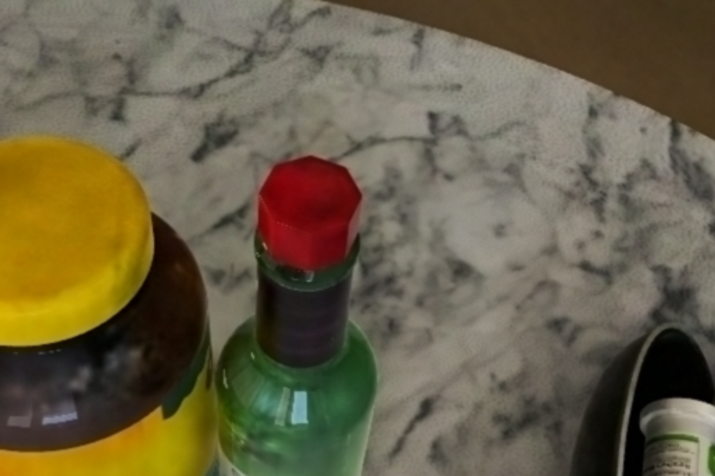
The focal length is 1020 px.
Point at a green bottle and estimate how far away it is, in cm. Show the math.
Pixel: (325, 407)
Edges: (215, 387), (376, 400)
Size in pixels = √((376 − 215)² + (400 − 387)²) = 162 px
Real size ≈ 4.7 cm
Distance = focal length × real size / size in pixels = 1020 × 4.7 / 162 = 29.6 cm
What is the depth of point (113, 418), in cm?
25.6
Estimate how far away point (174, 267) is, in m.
0.28
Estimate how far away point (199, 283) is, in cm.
28.2
